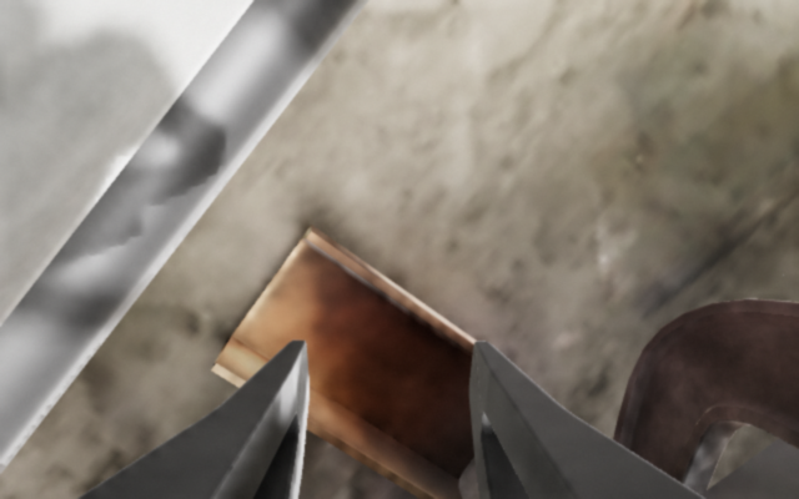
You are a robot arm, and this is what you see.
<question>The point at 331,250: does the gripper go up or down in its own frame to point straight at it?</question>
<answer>Down.</answer>
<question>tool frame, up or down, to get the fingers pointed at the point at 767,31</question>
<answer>Up.</answer>
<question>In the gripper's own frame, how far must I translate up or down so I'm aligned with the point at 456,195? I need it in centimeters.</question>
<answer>Down: 2.7 centimeters.</answer>
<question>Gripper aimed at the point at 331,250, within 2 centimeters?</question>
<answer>No.</answer>
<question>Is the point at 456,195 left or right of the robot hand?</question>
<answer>Right.</answer>
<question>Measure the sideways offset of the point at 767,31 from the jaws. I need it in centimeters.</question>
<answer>Right: 18.3 centimeters.</answer>
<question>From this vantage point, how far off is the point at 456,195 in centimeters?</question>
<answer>About 25.8 centimeters.</answer>
